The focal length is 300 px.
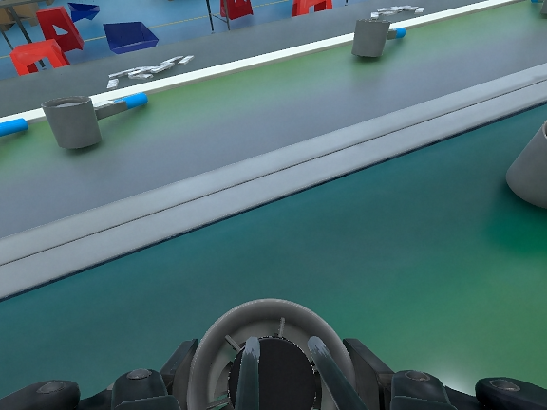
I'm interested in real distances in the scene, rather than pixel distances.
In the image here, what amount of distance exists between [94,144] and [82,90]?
0.737ft

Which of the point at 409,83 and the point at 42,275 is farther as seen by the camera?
the point at 409,83

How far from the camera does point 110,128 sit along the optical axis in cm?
43.9

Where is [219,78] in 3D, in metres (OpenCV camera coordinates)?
(-0.101, -0.234, 0.558)

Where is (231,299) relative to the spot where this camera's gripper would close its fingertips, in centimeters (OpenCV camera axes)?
(-2.9, 0.4, 9.6)

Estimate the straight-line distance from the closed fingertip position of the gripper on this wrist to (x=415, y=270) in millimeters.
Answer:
153

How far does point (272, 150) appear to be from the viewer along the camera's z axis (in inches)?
14.38

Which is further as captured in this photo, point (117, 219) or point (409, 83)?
point (409, 83)

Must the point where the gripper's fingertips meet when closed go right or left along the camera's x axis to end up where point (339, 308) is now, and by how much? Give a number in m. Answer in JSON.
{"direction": "right", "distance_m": 0.046}

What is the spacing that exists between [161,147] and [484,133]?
38.3 cm

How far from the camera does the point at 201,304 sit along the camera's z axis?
217 millimetres

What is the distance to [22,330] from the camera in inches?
8.18

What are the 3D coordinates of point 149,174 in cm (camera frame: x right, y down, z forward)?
(-14.5, -3.6, 34.6)

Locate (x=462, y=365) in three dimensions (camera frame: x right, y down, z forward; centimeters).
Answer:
(10.9, 9.3, 18.4)

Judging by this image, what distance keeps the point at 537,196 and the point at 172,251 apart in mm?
306

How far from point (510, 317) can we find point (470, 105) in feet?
0.960

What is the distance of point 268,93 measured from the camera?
49.0 cm

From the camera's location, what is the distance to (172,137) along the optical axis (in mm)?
407

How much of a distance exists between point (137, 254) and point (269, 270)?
0.374 feet

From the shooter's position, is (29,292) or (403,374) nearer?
(403,374)

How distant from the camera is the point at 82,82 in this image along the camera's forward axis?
0.594 metres

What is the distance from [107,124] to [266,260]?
36.3cm

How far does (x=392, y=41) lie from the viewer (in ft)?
2.086

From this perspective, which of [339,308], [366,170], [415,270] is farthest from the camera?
[366,170]

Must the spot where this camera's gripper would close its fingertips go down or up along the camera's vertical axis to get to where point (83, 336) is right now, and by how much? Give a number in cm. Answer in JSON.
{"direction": "down", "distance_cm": 2.7}

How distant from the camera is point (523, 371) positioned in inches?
7.10

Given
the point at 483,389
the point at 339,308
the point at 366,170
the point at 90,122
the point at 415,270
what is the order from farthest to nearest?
the point at 90,122 → the point at 366,170 → the point at 415,270 → the point at 339,308 → the point at 483,389
